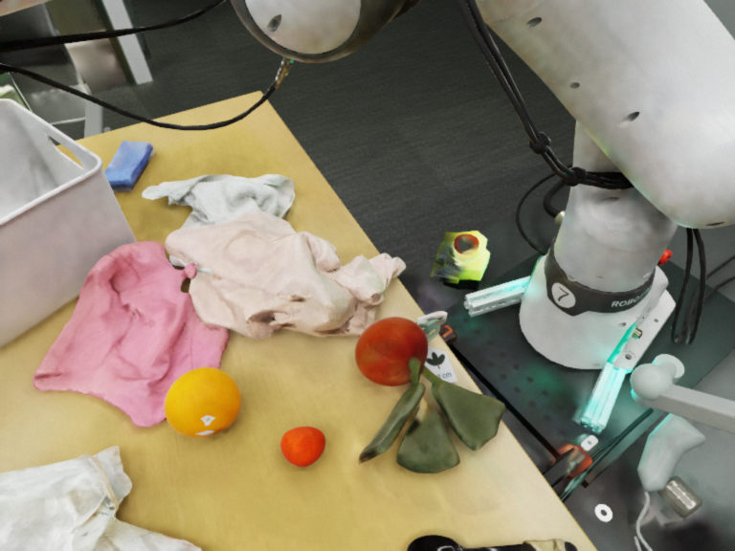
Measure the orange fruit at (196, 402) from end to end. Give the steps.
Physical size ≈ 7.5 cm
Opposite edges: (164, 402), (240, 402)
Apparent size = 240 - 164 = 76 px
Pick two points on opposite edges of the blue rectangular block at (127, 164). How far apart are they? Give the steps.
Physical size ≈ 5.8 cm
Opposite edges: (114, 156), (142, 173)
Apparent size = √((142 - 114)² + (173 - 156)²) = 33 px
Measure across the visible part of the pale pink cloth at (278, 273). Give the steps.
Physical size ≈ 15.9 cm
Opposite edges: (256, 339), (293, 230)
Apparent size = √((293 - 256)² + (339 - 230)²) = 115 px
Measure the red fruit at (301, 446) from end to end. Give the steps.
Physical size ≈ 4.5 cm
Opposite edges: (280, 446), (325, 446)
Apparent size = 325 - 280 = 45 px
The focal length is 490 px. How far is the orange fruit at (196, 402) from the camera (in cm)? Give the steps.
Depth = focal length × physical size / apparent size = 490 × 7.5 / 76 = 48.4 cm
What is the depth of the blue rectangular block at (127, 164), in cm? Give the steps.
Depth = focal length × physical size / apparent size = 490 × 5.8 / 33 = 86.1 cm
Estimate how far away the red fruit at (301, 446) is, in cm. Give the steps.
Depth = focal length × physical size / apparent size = 490 × 4.5 / 45 = 49.0 cm
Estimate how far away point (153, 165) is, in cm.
86.9
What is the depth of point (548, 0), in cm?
31.4
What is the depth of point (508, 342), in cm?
68.1
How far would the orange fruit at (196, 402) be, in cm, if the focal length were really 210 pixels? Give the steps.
Depth = focal length × physical size / apparent size = 210 × 7.5 / 76 = 20.7 cm
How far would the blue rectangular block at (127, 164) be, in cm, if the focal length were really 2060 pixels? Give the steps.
Depth = focal length × physical size / apparent size = 2060 × 5.8 / 33 = 362.1 cm
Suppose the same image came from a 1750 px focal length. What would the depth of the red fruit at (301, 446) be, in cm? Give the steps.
Depth = focal length × physical size / apparent size = 1750 × 4.5 / 45 = 175.0 cm
